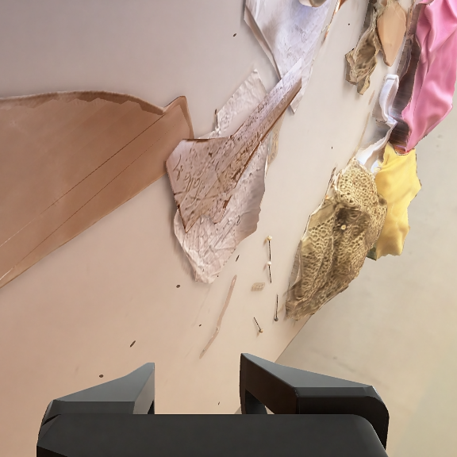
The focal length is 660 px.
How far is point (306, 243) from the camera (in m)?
0.877
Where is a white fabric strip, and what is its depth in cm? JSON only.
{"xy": [385, 97], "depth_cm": 92.1}
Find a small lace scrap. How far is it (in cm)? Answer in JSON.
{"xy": [358, 67], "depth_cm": 79.6}
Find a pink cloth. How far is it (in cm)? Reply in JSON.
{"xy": [414, 105], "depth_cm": 97.9}
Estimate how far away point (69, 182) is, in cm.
41.5
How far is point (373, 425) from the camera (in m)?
0.143
